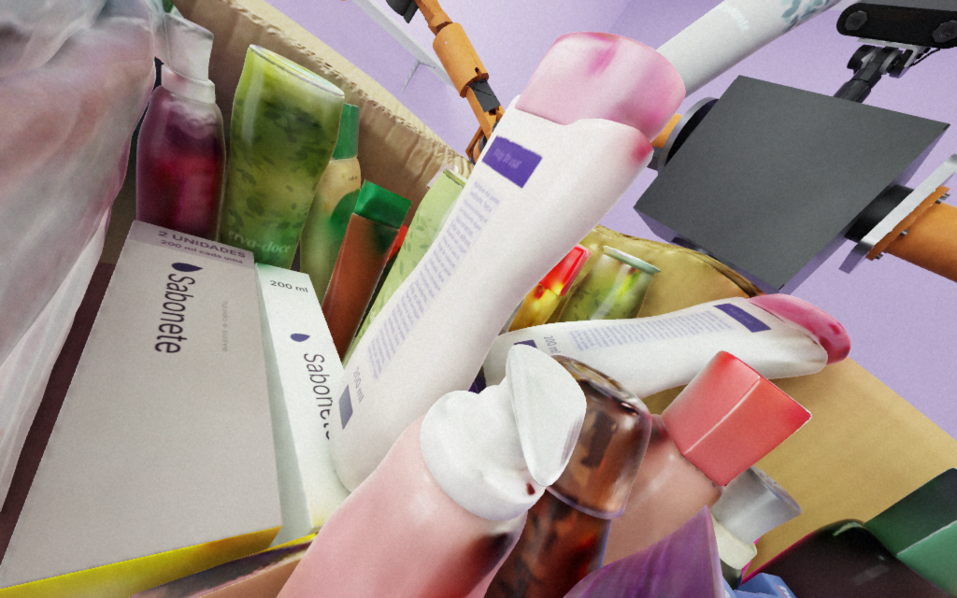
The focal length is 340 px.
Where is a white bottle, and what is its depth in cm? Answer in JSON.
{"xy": [453, 322], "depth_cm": 11.7}
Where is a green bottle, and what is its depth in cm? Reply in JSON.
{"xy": [274, 198], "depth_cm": 21.7}
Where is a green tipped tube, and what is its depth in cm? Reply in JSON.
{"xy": [375, 225], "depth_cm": 24.7}
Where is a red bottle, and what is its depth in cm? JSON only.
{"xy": [178, 201], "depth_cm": 20.1}
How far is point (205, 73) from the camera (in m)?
0.185
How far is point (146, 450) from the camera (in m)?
0.110
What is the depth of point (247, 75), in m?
0.186
